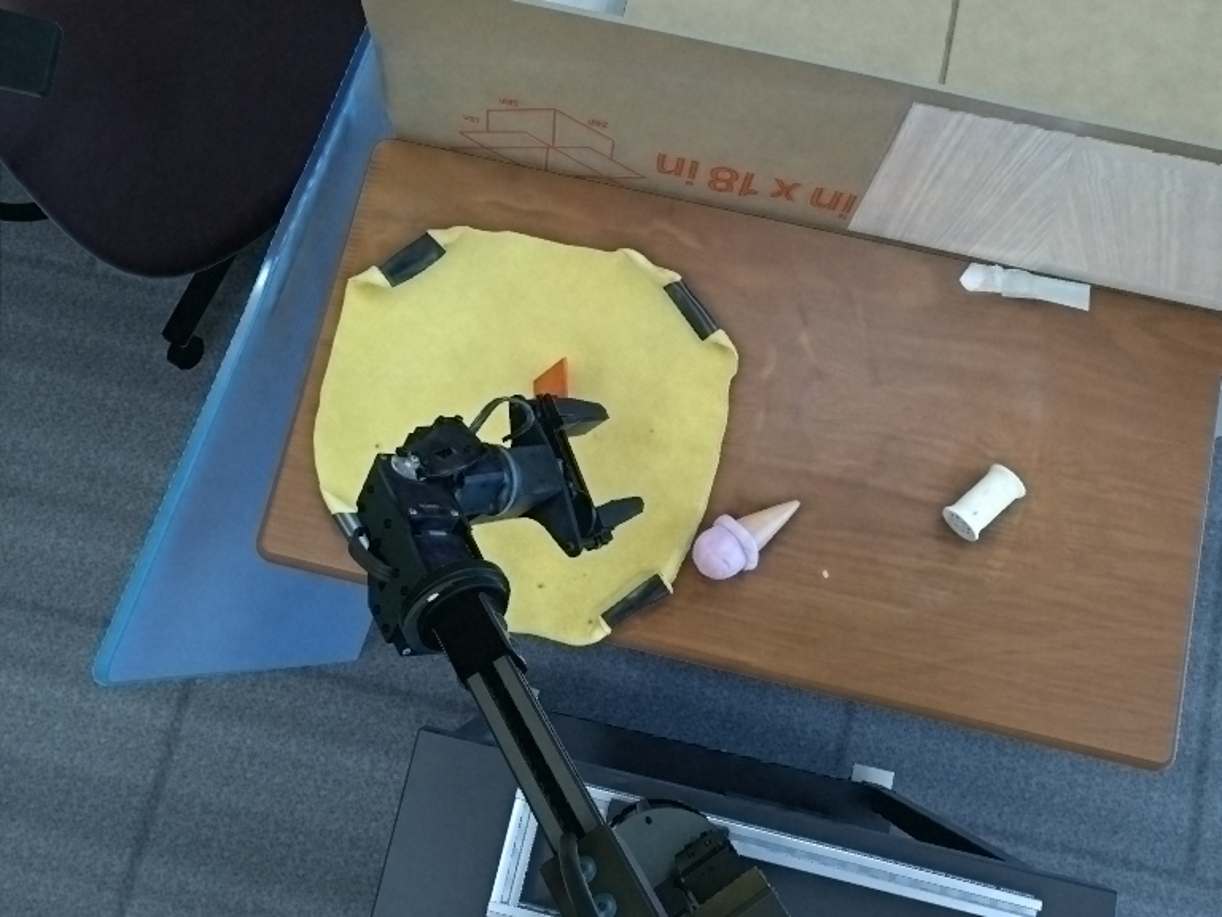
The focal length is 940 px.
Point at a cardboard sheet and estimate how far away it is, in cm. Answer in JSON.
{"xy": [594, 64], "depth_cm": 61.3}
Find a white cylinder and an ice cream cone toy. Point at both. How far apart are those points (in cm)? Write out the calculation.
White cylinder: pixel (982, 497), depth ≈ 65.8 cm
Ice cream cone toy: pixel (719, 550), depth ≈ 63.6 cm
Offset across the image ≈ 18.9 cm
Depth offset = 65.8 - 63.6 = 2.2 cm
Distance = sqrt(offset across the image^2 + depth offset^2) = sqrt(18.9^2 + 2.2^2) = 19.0 cm
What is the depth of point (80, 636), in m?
1.349
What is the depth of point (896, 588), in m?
0.673
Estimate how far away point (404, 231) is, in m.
0.720
